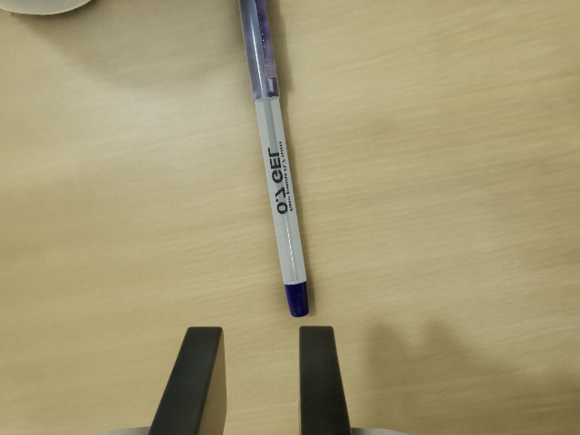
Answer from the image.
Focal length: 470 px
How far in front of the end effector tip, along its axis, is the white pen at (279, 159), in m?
0.099 meters.
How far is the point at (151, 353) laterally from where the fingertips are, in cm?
Left 5.6 centimeters.
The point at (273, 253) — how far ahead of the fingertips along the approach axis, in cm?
10.1 centimeters.
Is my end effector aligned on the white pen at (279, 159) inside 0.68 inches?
Nope.
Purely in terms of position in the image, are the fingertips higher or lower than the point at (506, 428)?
Higher.
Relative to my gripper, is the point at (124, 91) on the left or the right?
Left.
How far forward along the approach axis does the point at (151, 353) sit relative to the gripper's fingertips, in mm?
98 millimeters.
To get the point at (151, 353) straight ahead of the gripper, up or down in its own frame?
Down.
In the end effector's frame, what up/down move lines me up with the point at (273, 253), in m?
Down 0.013 meters.
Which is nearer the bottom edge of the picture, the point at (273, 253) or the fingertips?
The fingertips.
